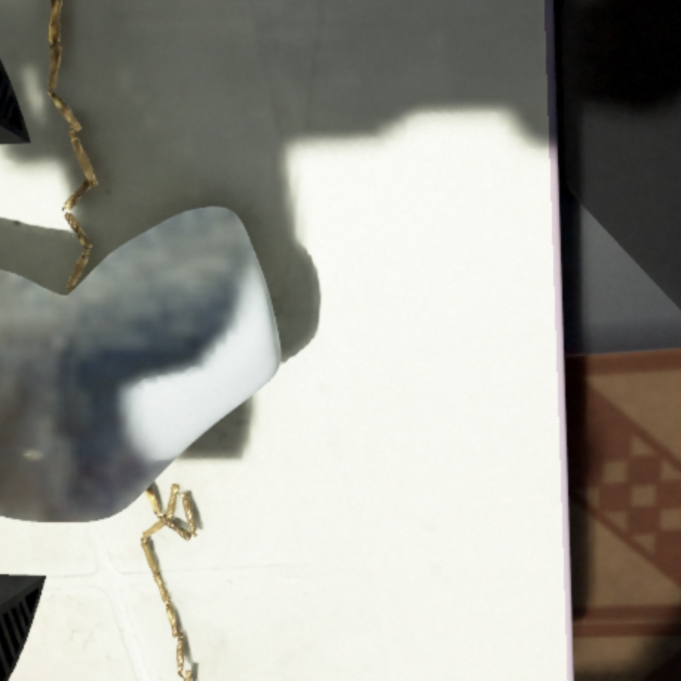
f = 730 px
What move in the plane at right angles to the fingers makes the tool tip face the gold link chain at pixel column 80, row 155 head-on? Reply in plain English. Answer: Adjust 1 mm right and 55 mm up.
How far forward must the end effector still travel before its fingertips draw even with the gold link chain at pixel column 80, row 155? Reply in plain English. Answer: Approx. 20 mm.
